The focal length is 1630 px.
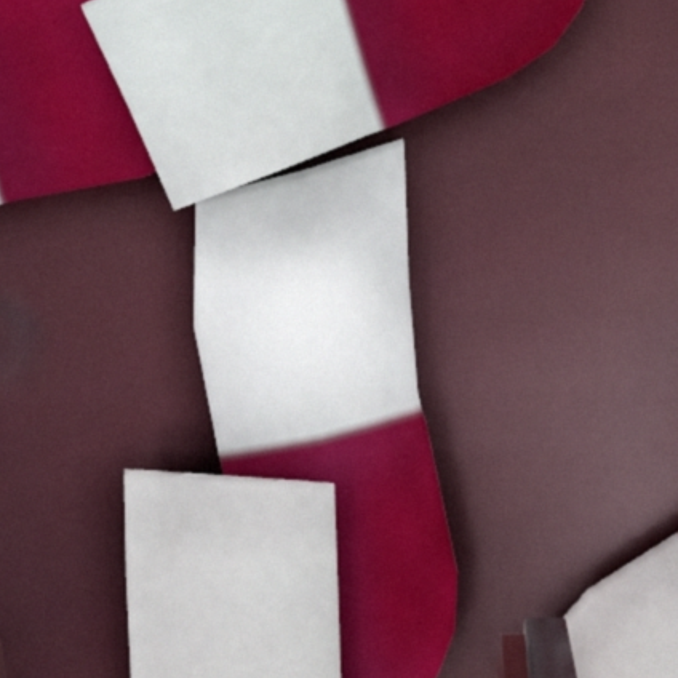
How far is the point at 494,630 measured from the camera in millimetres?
179

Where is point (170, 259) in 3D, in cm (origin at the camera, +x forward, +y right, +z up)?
(17.5, -1.8, 0.8)

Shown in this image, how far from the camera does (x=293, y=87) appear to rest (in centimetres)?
16.5

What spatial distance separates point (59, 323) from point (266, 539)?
32 millimetres

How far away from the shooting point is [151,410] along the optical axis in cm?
17.7

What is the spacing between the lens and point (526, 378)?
0.175 meters

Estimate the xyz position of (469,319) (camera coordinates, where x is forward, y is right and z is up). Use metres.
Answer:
(0.174, 0.014, 0.002)

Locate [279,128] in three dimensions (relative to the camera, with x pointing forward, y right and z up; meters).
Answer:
(0.165, -0.006, 0.021)

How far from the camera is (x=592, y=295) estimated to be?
0.173m

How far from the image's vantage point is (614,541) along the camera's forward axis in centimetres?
17.7

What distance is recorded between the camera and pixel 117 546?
18.0 cm

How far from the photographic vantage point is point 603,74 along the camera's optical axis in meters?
0.169

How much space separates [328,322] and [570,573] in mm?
38

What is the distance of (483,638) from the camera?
179 millimetres
